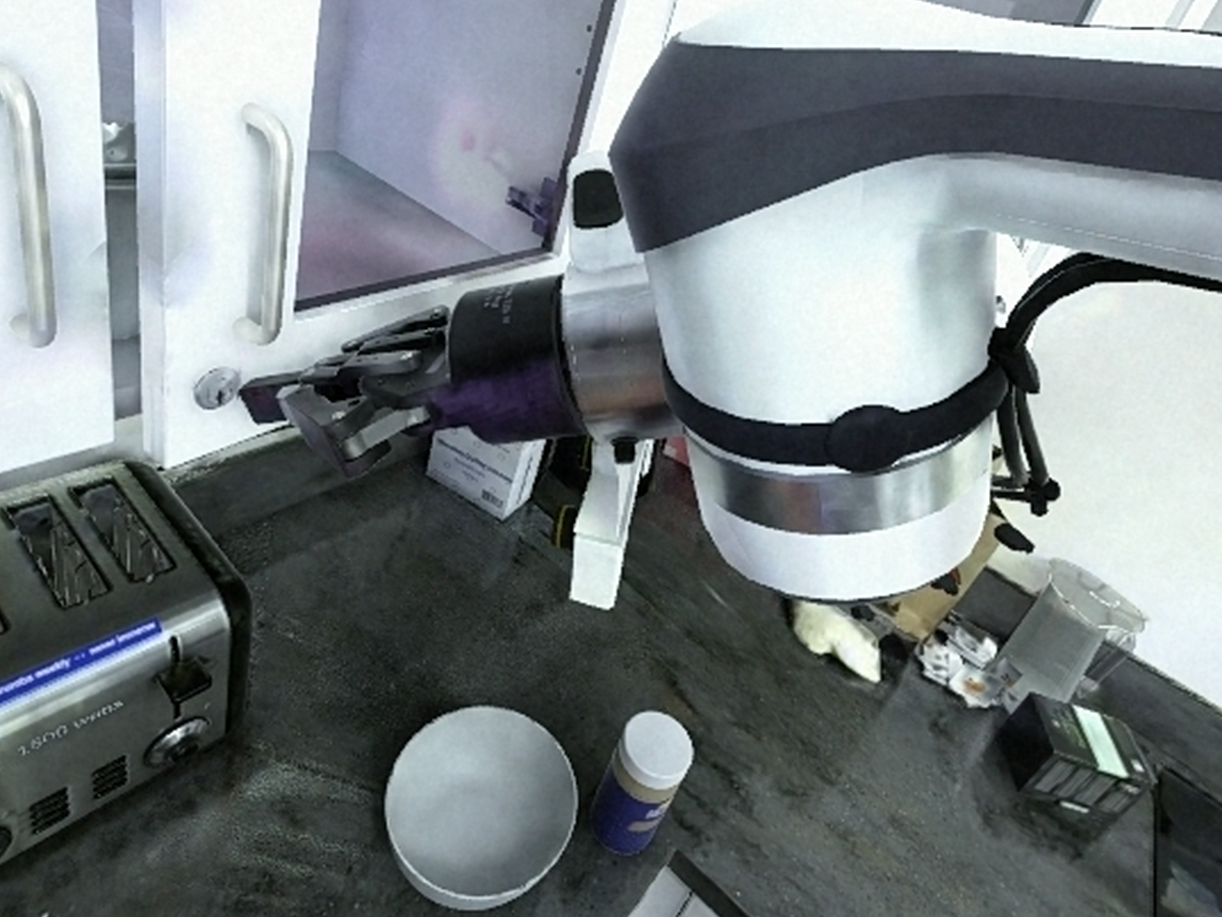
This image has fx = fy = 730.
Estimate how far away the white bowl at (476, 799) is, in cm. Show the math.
Actual span: about 16.8 cm
Opposite edges: (411, 739), (545, 873)
Apparent span = sqrt((545 - 411)^2 + (873 - 739)^2) = 190 px
Distance from the camera = focal length * actual span / apparent span = 730 * 16.8 / 190 = 64.5 cm
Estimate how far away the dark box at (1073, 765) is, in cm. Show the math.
Actual span: about 12.3 cm
Opposite edges: (1060, 807), (1091, 712)
Apparent span = sqrt((1091 - 1060)^2 + (807 - 712)^2) = 100 px
Distance from the camera = focal length * actual span / apparent span = 730 * 12.3 / 100 = 89.8 cm
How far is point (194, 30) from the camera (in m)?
0.273
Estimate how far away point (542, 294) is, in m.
0.312
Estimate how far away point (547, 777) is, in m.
0.721
